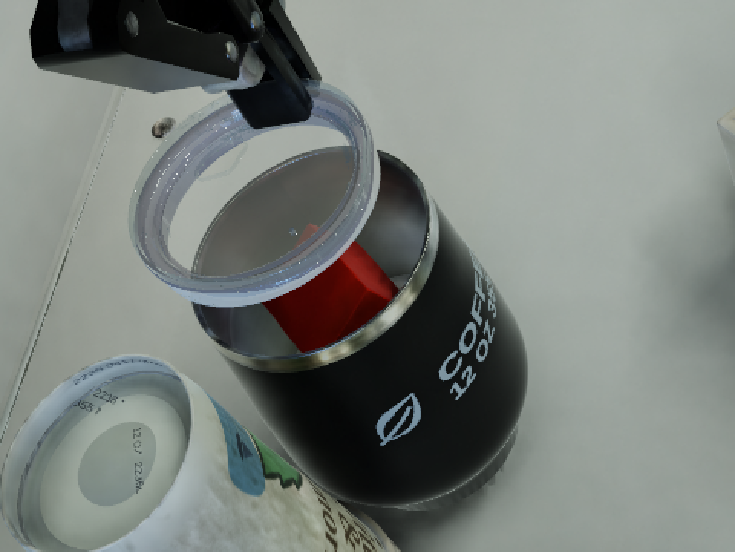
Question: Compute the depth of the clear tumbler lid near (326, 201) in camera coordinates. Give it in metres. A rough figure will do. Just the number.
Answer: 0.41

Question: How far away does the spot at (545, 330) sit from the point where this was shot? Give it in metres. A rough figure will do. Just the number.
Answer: 0.52

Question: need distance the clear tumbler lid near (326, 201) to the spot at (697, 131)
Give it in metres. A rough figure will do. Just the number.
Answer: 0.20

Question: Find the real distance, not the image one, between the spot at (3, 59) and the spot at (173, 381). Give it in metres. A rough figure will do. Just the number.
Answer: 0.29

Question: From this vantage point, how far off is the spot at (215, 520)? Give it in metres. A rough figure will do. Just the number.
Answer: 0.37

